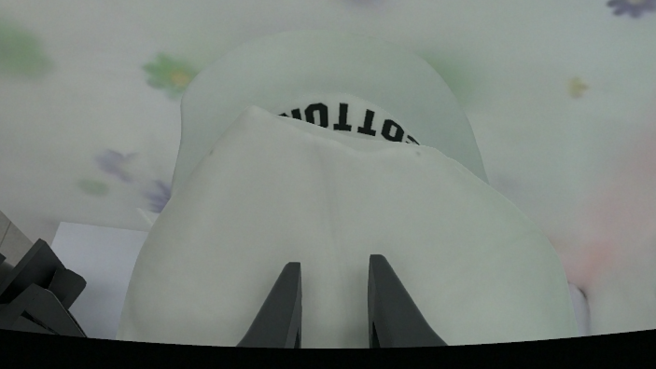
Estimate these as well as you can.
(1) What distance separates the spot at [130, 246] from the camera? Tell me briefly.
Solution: Somewhere near 66 centimeters.
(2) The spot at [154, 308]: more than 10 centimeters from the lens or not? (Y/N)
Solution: Y
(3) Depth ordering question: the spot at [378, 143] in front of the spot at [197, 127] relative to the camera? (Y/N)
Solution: Y
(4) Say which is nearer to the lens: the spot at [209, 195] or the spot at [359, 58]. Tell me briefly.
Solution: The spot at [209, 195] sits closer.
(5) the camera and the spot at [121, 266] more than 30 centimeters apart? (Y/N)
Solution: Y
